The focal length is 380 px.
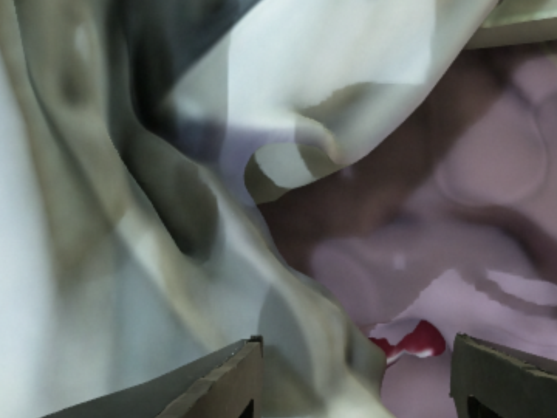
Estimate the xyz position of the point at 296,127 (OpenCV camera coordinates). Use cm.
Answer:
(0.6, -2.2, 10.3)

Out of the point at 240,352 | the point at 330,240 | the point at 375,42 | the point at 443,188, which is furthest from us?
the point at 330,240

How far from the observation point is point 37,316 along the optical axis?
7.4 centimetres

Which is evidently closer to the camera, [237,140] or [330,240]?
[237,140]

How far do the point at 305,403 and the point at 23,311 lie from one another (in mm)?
65

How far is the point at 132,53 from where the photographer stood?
4.52 inches

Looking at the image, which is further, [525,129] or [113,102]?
[525,129]

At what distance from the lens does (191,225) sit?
11.0 centimetres

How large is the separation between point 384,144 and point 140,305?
0.12 meters

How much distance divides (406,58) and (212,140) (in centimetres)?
6.2

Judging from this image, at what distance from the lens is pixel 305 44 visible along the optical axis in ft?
0.32

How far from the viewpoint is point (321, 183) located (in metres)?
0.17

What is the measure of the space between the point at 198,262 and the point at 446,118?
0.373ft

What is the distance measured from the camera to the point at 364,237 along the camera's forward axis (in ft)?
0.52

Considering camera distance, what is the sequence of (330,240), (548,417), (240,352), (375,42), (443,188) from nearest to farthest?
(548,417) → (240,352) → (375,42) → (443,188) → (330,240)

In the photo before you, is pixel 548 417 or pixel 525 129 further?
pixel 525 129

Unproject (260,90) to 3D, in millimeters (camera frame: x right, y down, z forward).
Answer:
(-4, -33, 105)

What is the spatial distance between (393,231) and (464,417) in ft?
0.30

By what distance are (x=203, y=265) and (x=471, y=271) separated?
0.356 ft

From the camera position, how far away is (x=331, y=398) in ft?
0.34

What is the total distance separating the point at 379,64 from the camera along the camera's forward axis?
0.11 meters

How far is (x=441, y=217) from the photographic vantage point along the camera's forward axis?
0.483ft

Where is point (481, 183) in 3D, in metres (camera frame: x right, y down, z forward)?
(0.075, -0.010, 0.131)
